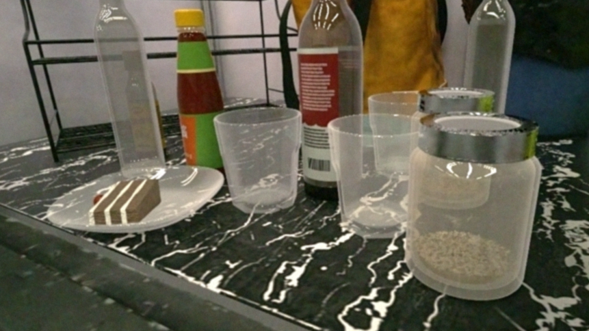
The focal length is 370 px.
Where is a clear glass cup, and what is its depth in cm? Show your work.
Position in the image: (254, 177)
Edges: (223, 160), (298, 160)
Size in the image = 298 - 223 = 75 px
Real size ≈ 7.2 cm
Depth = focal length * real size / size in the image = 370 * 7.2 / 75 = 35.5 cm
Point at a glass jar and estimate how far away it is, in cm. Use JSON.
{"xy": [481, 247], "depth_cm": 21.6}
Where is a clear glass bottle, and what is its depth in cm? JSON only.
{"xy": [131, 139], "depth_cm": 44.8}
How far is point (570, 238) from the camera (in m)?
0.295
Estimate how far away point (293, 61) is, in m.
0.994
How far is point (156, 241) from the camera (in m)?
0.312
